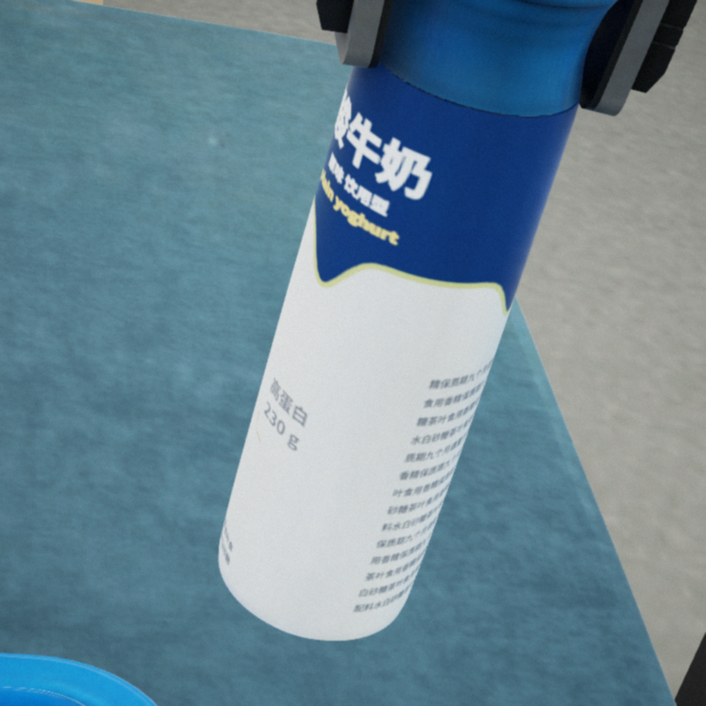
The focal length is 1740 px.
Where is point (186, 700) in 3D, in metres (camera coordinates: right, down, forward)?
(-0.058, 0.121, 0.605)

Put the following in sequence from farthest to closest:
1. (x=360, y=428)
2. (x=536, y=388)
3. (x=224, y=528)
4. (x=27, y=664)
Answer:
(x=536, y=388) > (x=27, y=664) > (x=224, y=528) > (x=360, y=428)

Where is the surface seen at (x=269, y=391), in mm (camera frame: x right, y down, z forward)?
(-19, 9, 388)

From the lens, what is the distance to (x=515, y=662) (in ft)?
2.166

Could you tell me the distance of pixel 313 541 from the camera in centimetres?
39.2

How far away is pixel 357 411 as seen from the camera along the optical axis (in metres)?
0.372

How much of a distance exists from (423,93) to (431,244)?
0.032 metres

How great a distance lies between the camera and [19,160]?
888 mm

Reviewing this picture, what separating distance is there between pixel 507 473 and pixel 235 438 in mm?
121

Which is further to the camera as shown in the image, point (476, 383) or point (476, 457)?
point (476, 457)

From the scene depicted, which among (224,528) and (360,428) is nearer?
(360,428)

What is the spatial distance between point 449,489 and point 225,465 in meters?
0.097

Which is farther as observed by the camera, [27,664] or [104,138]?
[104,138]

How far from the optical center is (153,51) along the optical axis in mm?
1032

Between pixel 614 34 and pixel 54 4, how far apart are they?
30.18 inches

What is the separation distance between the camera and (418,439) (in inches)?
14.87

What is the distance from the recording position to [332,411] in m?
0.374

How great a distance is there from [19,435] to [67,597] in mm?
96

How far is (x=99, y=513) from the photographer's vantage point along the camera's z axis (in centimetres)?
67.6

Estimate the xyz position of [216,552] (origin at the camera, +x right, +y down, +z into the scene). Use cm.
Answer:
(-5.3, 7.7, 67.3)

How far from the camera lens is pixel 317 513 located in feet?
1.272

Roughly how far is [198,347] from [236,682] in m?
0.209

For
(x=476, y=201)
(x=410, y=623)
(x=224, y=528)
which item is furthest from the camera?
(x=410, y=623)
